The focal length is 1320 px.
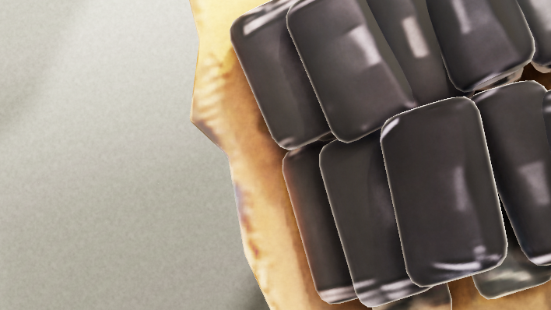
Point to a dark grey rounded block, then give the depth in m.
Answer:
(337, 8), 0.613 m

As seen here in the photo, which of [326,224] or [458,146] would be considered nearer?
[458,146]

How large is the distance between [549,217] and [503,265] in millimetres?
32

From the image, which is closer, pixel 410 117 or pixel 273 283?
pixel 410 117

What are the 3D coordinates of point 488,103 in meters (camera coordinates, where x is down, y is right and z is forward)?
(-0.023, 0.095, 0.589)

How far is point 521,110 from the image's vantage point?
58.7cm

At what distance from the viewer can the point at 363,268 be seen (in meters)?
0.605

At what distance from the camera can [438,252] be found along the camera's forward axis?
0.574 meters

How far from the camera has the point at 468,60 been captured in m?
0.592

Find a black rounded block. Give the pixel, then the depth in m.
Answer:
(469, 30), 0.595 m

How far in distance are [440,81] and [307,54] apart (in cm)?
6.3

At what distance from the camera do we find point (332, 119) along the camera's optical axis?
23.90 inches

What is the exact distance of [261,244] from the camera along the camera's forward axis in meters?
0.642

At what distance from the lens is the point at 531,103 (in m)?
0.586

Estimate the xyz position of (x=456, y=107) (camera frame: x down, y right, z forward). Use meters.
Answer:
(-0.021, 0.080, 0.585)

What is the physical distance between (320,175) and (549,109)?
11.4cm

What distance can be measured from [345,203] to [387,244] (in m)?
0.029

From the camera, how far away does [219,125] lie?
0.653m

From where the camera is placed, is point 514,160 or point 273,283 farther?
point 273,283
